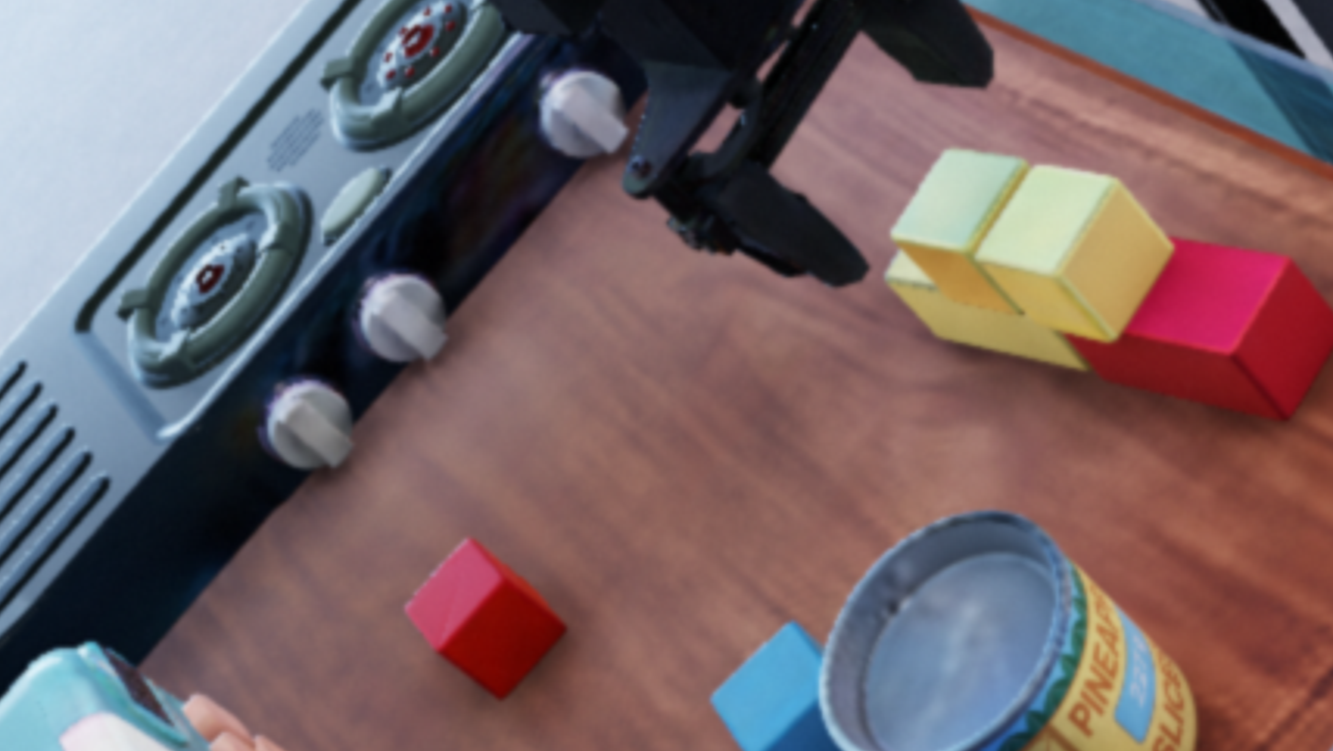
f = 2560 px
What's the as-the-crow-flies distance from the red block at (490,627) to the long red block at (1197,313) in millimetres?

228mm

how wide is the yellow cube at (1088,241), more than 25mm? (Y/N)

Y

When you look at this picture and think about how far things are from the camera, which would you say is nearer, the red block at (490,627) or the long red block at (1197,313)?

the long red block

